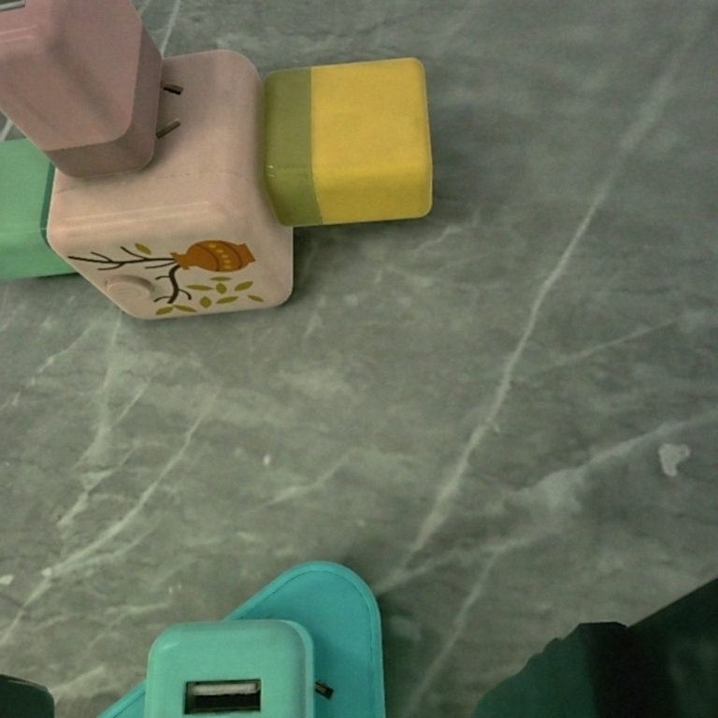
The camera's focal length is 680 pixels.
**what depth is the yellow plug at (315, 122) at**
about 7.4 inches

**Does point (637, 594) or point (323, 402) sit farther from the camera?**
point (323, 402)

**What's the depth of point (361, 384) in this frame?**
about 8.3 inches

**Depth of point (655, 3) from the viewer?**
about 9.5 inches

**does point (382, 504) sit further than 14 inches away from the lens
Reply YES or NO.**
NO

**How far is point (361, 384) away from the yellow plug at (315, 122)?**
about 3.1 inches

